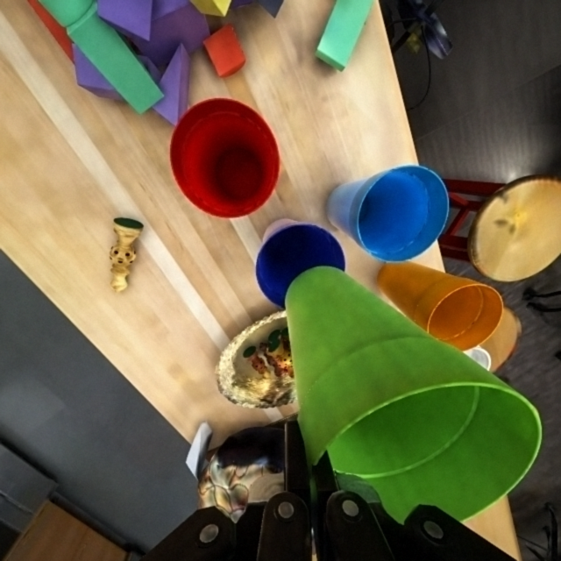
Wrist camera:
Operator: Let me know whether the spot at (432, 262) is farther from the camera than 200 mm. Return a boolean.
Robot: True
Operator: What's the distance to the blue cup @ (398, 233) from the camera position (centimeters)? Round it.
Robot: 29 cm
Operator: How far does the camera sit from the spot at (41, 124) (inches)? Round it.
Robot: 12 in
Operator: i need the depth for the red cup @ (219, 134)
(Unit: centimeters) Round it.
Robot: 26 cm
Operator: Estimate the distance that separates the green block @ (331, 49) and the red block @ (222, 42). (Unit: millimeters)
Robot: 123 mm
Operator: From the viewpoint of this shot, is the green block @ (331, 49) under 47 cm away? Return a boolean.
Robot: True
